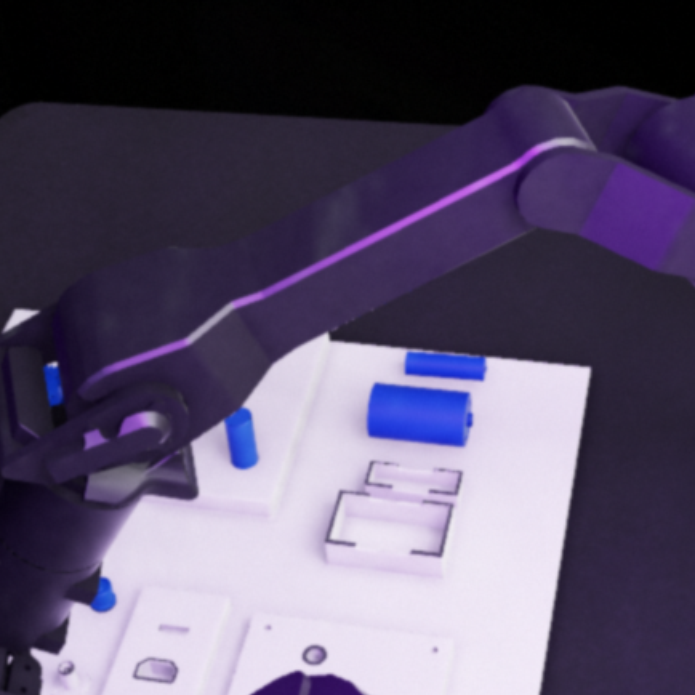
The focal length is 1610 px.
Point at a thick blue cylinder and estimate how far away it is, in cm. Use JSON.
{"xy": [420, 415], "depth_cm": 93.9}
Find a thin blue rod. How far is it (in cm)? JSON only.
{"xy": [474, 365], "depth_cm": 98.8}
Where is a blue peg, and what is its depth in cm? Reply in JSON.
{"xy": [242, 447], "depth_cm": 92.4}
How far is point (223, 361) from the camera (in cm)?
62.7
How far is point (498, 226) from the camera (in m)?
0.628
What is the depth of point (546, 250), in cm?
109.4
